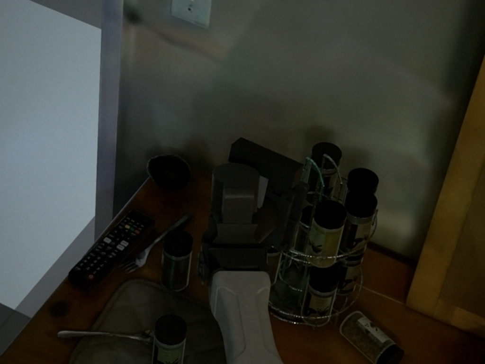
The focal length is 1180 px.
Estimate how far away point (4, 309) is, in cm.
281.0
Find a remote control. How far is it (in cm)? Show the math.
Position in the image: (86, 278)
Edges: (101, 239), (122, 261)
Apparent span = sqrt((122 - 101)**2 + (261 - 239)**2) = 30 px
True span ~ 4.6 cm
Depth = focal length * true span / apparent span = 1180 * 4.6 / 30 = 180.9 cm
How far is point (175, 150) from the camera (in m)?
1.962
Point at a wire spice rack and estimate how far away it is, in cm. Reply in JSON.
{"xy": [291, 300], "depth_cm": 176.1}
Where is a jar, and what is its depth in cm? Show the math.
Position in the image: (319, 244)
Edges: (309, 235), (339, 243)
Apparent span = sqrt((339 - 309)**2 + (243 - 235)**2) = 31 px
True span ~ 4.3 cm
Depth = focal length * true span / apparent span = 1180 * 4.3 / 31 = 163.7 cm
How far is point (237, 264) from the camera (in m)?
1.367
